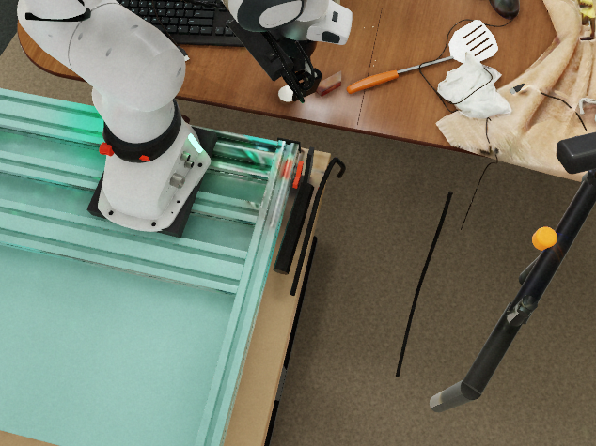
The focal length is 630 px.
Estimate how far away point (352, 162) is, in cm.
200.1
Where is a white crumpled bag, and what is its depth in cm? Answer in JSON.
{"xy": [457, 89], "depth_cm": 120.4}
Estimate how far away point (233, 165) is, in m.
1.161
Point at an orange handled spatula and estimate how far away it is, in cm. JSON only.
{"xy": [460, 50], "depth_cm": 126.0}
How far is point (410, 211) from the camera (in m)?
1.930
